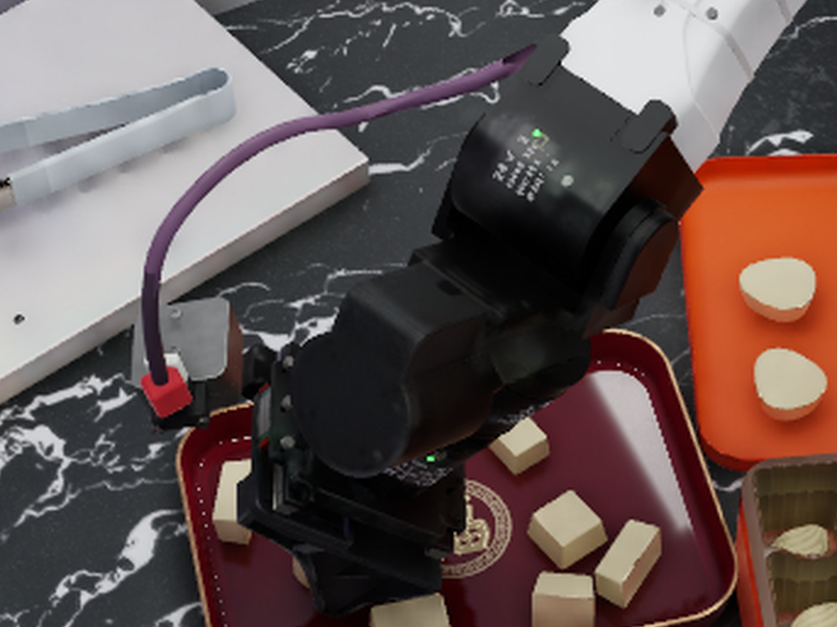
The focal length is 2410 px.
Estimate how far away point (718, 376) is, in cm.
116.2
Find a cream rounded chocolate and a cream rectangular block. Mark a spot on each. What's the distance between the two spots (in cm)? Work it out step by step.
Cream rounded chocolate: at (777, 379), depth ≈ 113.7 cm
Cream rectangular block: at (623, 572), depth ≈ 107.7 cm
Difference in the image plane ≈ 12.0 cm
Depth difference = 113.7 - 107.7 = 6.0 cm
Straight-line distance = sqrt(difference in the image plane^2 + depth difference^2) = sqrt(12.0^2 + 6.0^2) = 13.4 cm
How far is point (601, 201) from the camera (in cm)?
88.9
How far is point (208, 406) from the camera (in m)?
0.979
